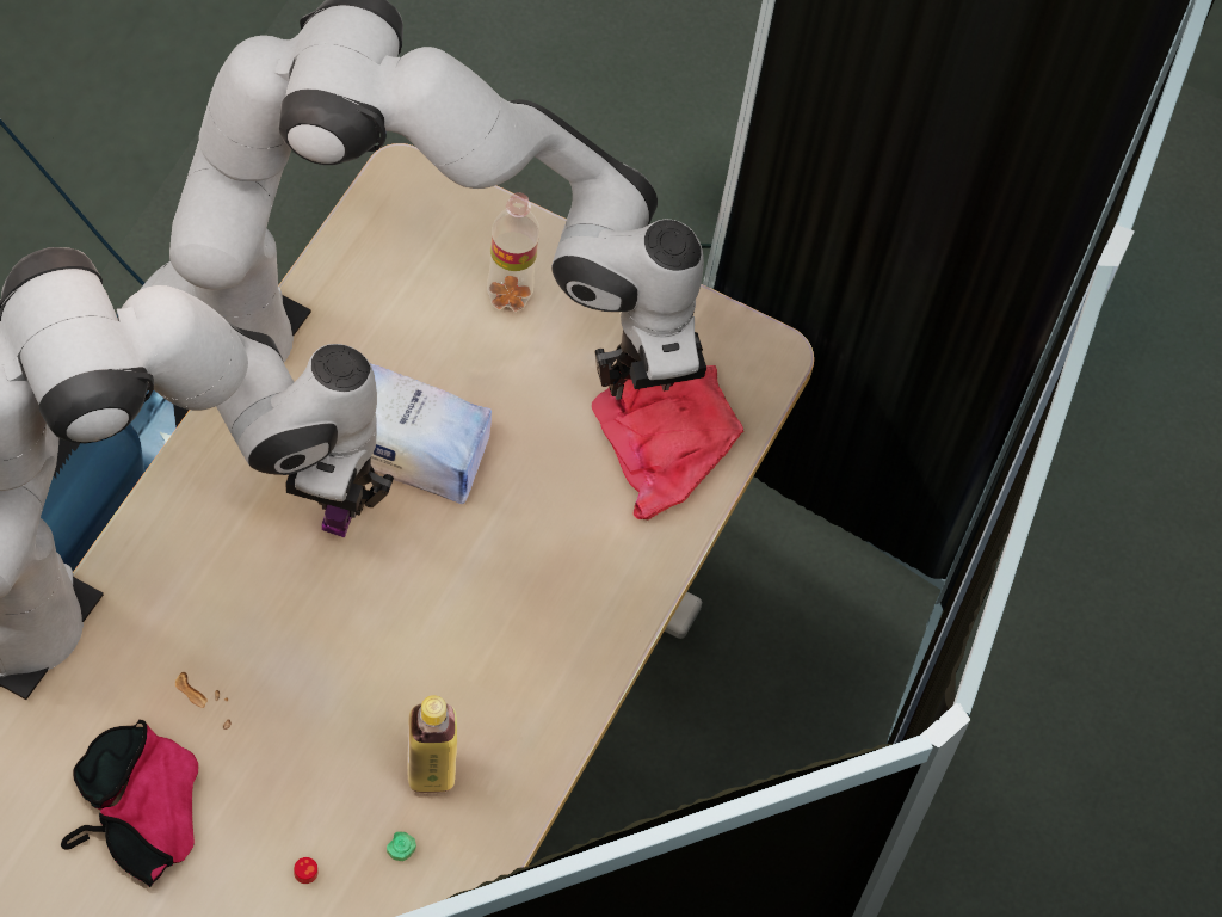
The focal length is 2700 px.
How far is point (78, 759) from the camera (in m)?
3.326
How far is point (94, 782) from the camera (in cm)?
330.3
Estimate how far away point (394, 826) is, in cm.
331.6
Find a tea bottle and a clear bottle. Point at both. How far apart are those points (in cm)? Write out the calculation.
Tea bottle: pixel (440, 768), depth ≈ 326.4 cm
Clear bottle: pixel (513, 275), depth ≈ 360.4 cm
Gap across the image ≈ 62.3 cm
Depth gap = 360.4 − 326.4 = 34.0 cm
Straight-line distance = √(gap across the image² + depth gap²) = √(62.3² + 34.0²) = 71.0 cm
